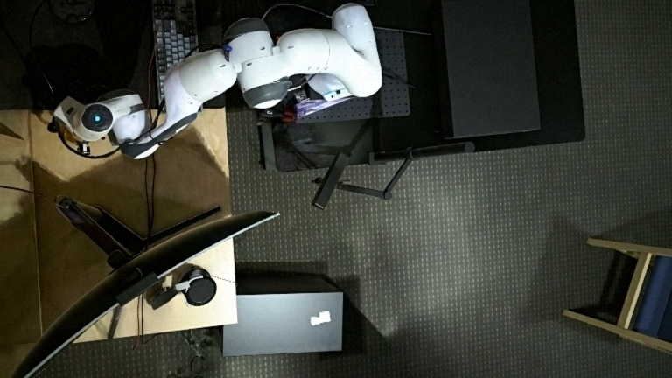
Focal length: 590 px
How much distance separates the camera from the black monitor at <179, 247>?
1.4 metres
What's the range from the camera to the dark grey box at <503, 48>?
2.1 metres
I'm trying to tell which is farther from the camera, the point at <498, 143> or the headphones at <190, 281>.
the point at <498, 143>
